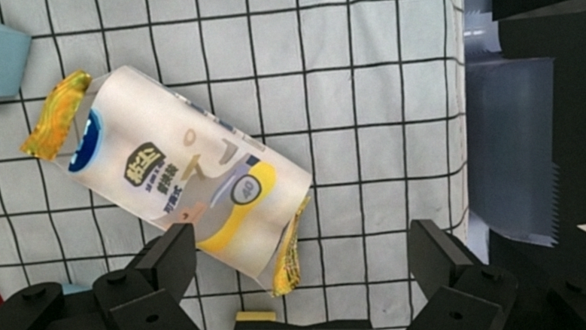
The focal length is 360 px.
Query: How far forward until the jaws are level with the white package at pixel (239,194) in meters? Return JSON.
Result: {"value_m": 0.105}
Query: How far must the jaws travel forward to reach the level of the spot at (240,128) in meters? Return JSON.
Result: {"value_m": 0.152}
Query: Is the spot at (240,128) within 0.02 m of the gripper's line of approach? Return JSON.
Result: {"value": false}
